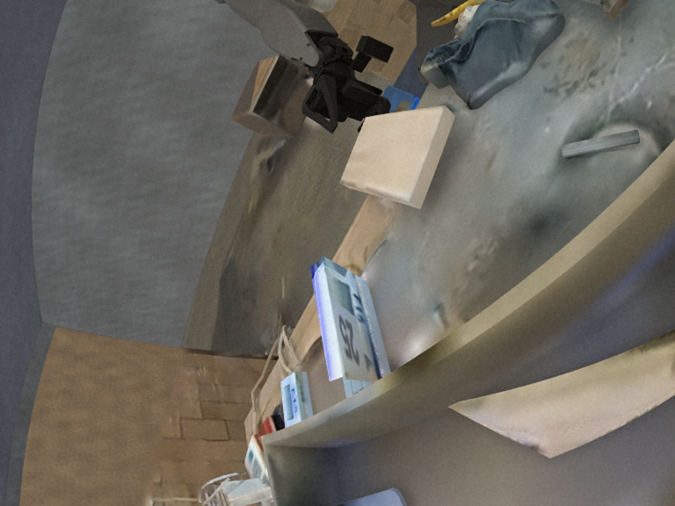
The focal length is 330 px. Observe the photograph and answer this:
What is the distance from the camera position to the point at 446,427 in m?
0.226

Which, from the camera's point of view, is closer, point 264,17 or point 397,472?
point 397,472

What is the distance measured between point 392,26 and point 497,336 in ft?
5.705

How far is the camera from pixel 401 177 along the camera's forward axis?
0.934 feet

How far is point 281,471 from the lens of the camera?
0.291 meters

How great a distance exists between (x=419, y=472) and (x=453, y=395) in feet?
0.321

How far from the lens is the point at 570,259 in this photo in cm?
9.8

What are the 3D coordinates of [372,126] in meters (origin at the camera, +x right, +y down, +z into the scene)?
(0.040, -0.147, 0.361)

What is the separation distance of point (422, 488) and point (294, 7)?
704mm

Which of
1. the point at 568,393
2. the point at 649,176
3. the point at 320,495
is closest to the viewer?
the point at 649,176

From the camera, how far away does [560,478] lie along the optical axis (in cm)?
13.8

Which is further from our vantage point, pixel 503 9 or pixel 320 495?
pixel 320 495

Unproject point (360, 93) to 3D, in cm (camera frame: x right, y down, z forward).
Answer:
(3.3, -22.5, 42.4)

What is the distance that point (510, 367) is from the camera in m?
0.174

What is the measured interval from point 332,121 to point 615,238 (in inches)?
13.83

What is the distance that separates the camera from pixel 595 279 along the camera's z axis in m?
0.108

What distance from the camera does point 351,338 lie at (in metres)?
0.282
